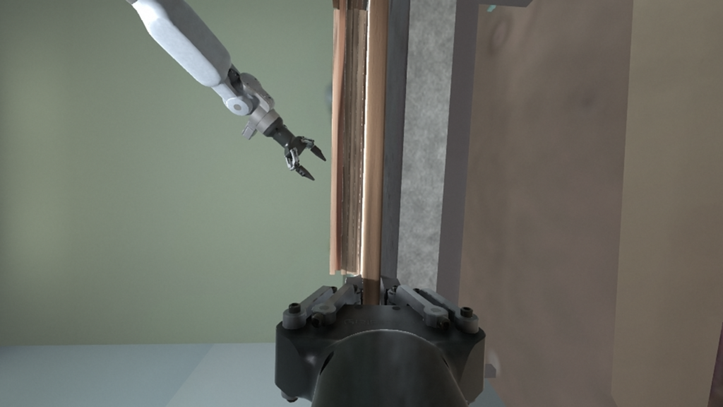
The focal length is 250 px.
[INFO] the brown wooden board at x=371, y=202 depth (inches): 8
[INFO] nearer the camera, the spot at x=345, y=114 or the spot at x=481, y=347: spot at x=481, y=347
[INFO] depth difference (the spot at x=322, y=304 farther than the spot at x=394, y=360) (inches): 2
